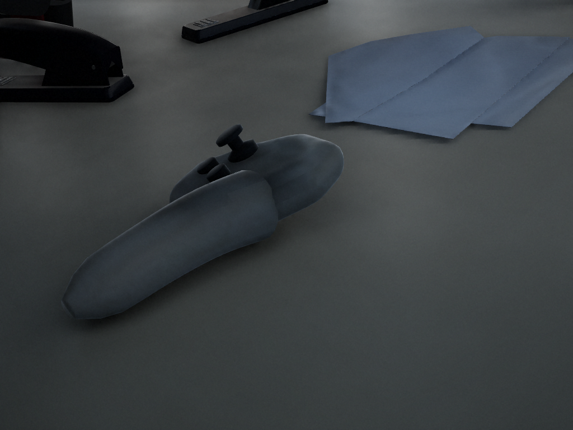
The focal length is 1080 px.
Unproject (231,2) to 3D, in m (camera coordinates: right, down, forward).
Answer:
(-0.048, -0.184, 0.938)

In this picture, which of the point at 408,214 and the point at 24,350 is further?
the point at 408,214

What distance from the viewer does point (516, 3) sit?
0.79 meters

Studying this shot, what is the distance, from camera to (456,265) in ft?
1.50

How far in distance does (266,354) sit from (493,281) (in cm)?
9.8

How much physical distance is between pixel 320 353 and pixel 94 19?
626 mm

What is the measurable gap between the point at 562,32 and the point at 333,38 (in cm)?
16.6

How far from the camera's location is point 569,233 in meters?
0.47

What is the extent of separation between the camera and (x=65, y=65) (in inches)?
29.14

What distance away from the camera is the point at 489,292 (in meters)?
0.43

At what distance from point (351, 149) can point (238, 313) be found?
0.561 ft

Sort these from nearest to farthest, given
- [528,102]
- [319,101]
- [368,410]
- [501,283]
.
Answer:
[368,410]
[501,283]
[528,102]
[319,101]

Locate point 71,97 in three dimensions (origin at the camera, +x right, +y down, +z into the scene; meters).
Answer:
(-0.148, -0.082, 0.747)

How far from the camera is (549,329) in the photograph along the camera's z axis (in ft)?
1.31

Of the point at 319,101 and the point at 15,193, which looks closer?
the point at 15,193

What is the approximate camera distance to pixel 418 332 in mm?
413

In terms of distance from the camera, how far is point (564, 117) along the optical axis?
583mm
